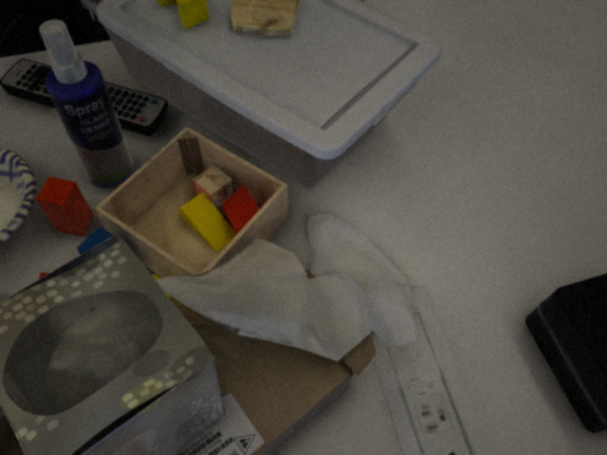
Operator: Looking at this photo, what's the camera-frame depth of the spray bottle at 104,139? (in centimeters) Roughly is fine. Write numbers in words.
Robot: Fifty-six centimetres.
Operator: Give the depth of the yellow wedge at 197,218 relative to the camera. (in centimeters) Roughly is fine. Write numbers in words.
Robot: Fifty-eight centimetres.
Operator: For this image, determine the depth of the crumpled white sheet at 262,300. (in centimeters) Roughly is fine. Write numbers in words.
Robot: Forty-six centimetres.
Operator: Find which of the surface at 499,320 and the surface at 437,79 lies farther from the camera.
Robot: The surface at 437,79.
